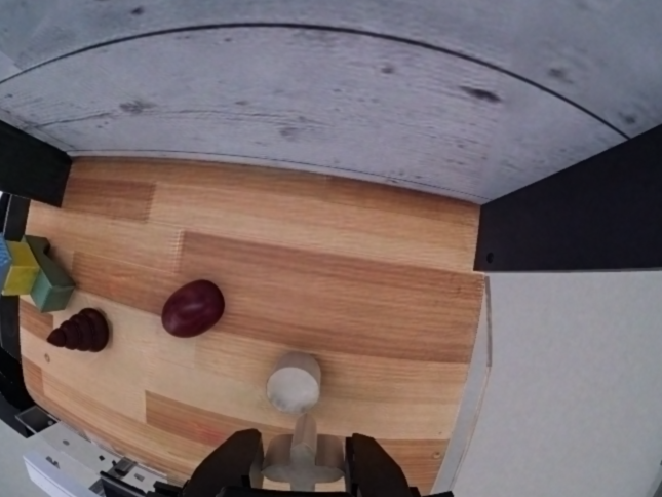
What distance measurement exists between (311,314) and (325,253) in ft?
0.125

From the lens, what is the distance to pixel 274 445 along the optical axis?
106 mm

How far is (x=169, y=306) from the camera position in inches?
6.27

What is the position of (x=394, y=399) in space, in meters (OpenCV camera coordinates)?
(0.042, 0.098, 0.171)

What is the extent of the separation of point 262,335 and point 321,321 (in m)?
0.038

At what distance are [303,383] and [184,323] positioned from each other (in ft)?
0.259

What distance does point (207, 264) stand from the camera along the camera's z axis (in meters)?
0.175

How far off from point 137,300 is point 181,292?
0.045m

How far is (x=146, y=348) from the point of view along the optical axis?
16.9 cm

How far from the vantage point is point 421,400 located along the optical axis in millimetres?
171

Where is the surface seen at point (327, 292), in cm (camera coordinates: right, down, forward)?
(-0.2, 2.6, 17.5)

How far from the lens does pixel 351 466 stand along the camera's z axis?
0.081 m

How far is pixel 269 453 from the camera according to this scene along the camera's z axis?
0.101 meters

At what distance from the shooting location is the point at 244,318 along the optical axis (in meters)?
0.173
